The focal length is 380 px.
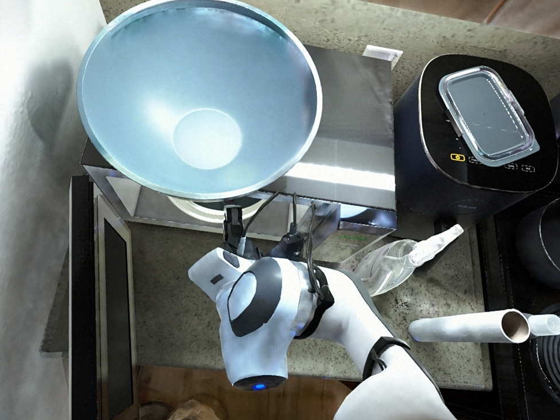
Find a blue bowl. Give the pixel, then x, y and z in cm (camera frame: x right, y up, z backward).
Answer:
(150, 113), at (-19.0, 14.1, -55.3)

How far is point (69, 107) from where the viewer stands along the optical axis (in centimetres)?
60.4

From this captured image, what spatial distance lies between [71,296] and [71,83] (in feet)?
1.123

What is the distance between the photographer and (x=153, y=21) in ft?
1.662

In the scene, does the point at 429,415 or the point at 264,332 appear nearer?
the point at 429,415

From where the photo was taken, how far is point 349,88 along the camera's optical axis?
0.655 metres

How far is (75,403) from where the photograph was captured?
1.440ft

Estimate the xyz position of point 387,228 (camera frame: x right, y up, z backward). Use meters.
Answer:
(0.165, -0.029, -0.581)

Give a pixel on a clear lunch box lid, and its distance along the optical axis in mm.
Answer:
(492, 134), 650 mm

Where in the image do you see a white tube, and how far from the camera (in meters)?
[477,329], 0.605 meters

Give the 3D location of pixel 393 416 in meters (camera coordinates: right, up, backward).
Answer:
(0.081, -0.147, -0.268)

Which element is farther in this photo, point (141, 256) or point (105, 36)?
point (141, 256)

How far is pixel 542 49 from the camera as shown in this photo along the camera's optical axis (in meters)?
0.704

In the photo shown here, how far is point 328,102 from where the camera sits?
0.638m

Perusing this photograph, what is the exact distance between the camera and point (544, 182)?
25.18 inches

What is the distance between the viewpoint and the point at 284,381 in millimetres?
484

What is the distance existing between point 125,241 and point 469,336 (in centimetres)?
62.8

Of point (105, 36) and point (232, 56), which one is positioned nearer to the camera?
point (105, 36)

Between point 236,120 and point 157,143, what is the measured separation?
4.96 inches

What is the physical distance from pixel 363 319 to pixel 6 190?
1.540ft
